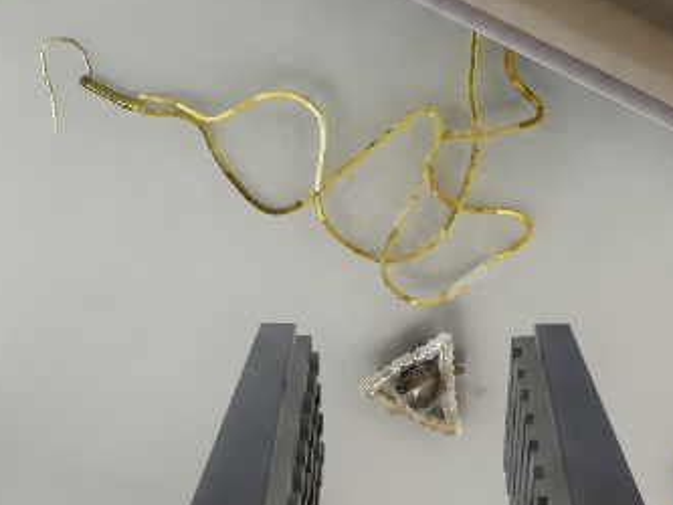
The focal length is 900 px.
The photo places the gold jewelry seen at (508, 57) at a depth of 0.150 m.
Relative to the camera, the point at (277, 7) sits at a depth of 0.153 m.
Measured point to point, the point at (277, 7) and the point at (199, 297) are 0.060 m apart.
A string stretched from the gold jewelry seen at (508, 57) to the triangular earring seen at (427, 386) would measure 0.065 m.
The camera is separated from the triangular earring seen at (427, 386) by 0.174 m.
